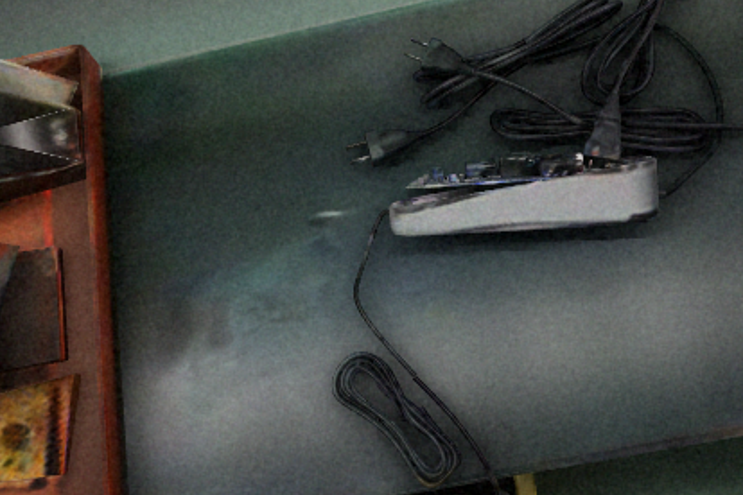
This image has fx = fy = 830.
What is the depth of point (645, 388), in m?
0.588
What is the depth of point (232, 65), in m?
0.704
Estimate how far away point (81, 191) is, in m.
0.685
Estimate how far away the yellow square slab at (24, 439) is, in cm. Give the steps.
True size ~ 6.6 cm
Opposite edges: (18, 389), (29, 478)
Apparent size = sqrt((29 - 18)**2 + (478 - 389)**2) = 90 px
Distance = focal length * true size / apparent size = 830 * 6.6 / 90 = 60.9 cm
